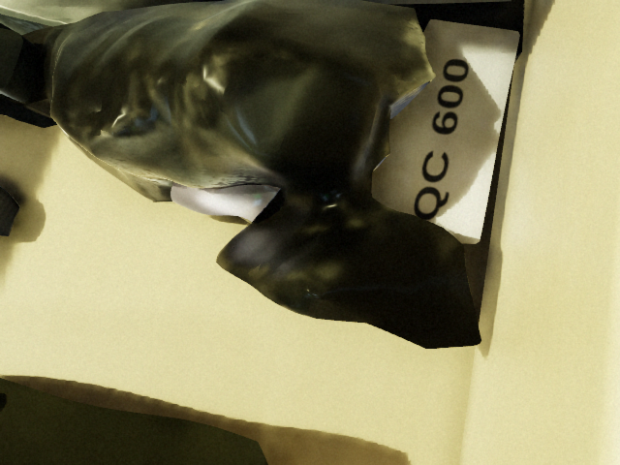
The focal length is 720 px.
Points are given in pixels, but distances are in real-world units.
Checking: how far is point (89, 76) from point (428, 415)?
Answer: roughly 5.6 inches
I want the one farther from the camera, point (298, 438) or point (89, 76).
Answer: point (298, 438)
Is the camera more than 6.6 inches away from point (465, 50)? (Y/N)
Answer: Y
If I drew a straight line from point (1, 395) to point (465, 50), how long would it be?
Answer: roughly 6.8 inches
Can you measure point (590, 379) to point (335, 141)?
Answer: roughly 4.1 inches
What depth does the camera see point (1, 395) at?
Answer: roughly 8.0 inches
